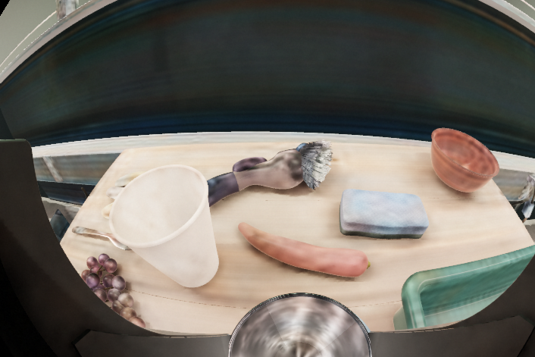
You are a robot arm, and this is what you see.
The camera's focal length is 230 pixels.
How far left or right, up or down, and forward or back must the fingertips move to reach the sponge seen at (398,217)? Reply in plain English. 12.7 centimeters to the right, 1.8 centimeters up and 16.5 centimeters forward to reach the sponge.
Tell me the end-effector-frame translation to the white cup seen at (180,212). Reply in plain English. Approximately 12.0 centimeters to the left, 3.1 centimeters up and 13.6 centimeters forward.
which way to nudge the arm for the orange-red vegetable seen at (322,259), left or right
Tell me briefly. Right, no doubt.
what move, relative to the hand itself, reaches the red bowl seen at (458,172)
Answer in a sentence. Go 24.9 centimeters to the right, 7.1 centimeters up and 20.2 centimeters forward.
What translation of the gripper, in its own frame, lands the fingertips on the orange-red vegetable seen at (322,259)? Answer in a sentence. Using the gripper's own axes, the move from the fingertips to the orange-red vegetable seen at (322,259) is 2.8 centimeters to the right, 1.3 centimeters down and 12.6 centimeters forward.
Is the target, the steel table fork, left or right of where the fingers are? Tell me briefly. Going by the photo, left.
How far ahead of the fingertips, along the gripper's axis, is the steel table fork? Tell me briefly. Roughly 15.6 centimeters ahead of the tips.
